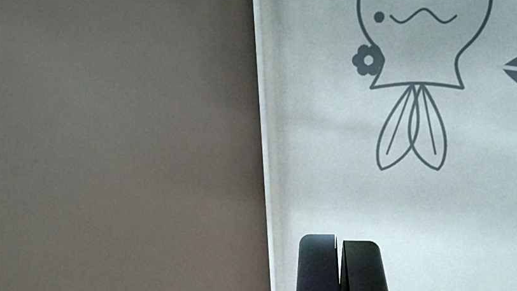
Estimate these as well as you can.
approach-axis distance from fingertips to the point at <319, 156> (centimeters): 10.2
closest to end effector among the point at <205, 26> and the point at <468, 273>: point at <205, 26>
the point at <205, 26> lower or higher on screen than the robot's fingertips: higher
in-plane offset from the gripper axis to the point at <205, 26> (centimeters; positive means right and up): -4.5, 3.5
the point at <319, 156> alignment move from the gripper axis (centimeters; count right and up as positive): -0.3, -1.5
